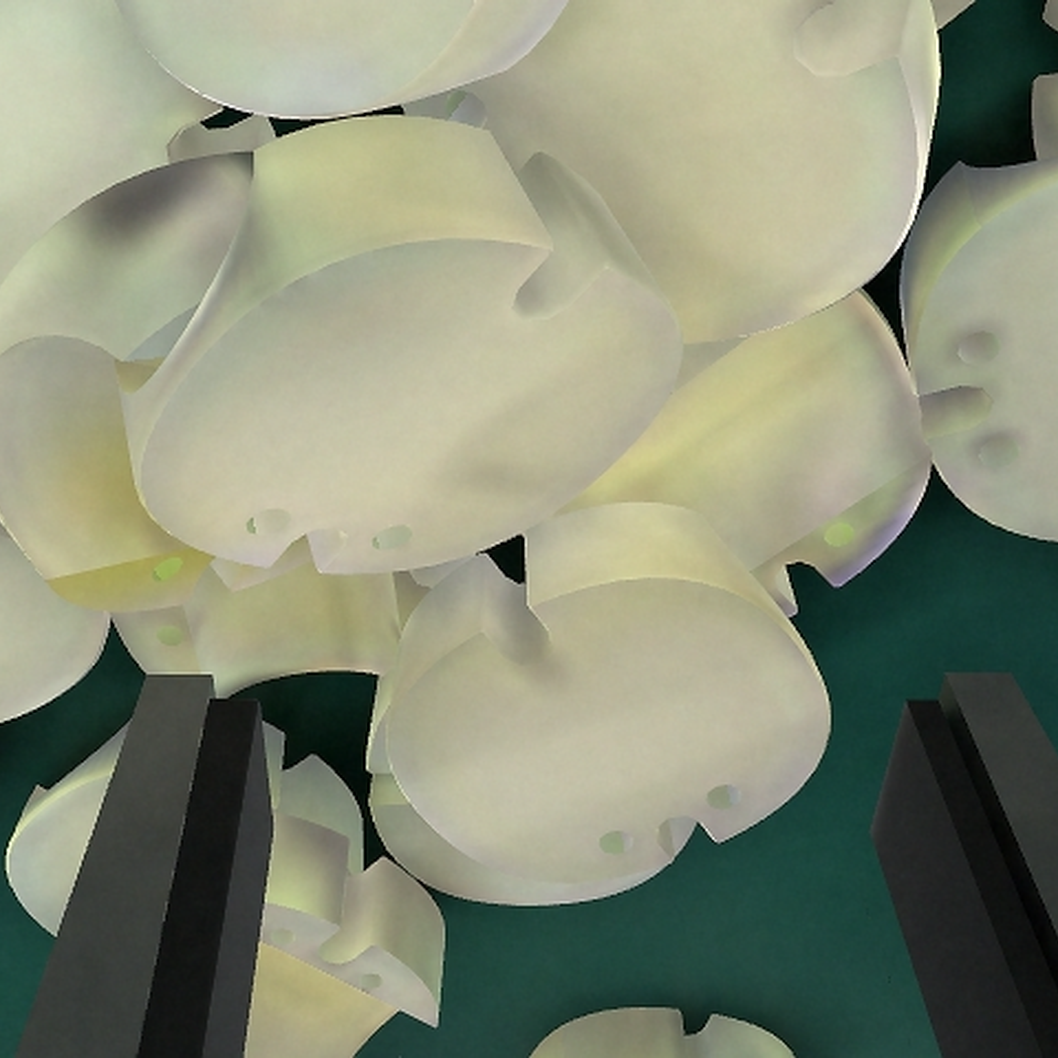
The width of the loose white insert at (483, 710) is 2.7 centimetres.
From the viewpoint of this photo, the loose white insert at (483, 710) is 8.6 centimetres away.
